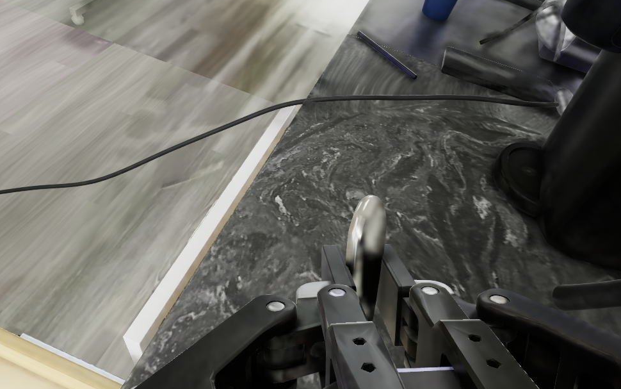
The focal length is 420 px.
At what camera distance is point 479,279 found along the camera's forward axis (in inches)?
18.89

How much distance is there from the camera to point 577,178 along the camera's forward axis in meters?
0.479

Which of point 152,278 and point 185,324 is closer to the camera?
point 185,324

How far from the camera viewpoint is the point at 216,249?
44.3 centimetres

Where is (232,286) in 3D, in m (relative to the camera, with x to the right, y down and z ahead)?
(-0.079, 0.093, 0.419)

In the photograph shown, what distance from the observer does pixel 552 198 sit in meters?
0.525

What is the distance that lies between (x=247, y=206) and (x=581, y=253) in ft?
1.354

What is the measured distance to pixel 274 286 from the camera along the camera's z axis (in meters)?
0.428

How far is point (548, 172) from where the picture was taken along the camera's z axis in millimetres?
566

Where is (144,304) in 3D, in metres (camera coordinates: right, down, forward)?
(-0.506, 0.333, 1.264)

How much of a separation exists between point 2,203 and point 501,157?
1.535 m

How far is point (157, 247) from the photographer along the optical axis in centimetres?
139.4

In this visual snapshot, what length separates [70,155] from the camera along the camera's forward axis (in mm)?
1577

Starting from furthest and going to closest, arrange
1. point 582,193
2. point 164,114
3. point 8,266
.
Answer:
point 164,114
point 8,266
point 582,193

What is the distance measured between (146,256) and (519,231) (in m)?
1.166

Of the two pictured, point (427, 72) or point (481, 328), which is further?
point (427, 72)

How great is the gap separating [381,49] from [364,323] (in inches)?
28.81
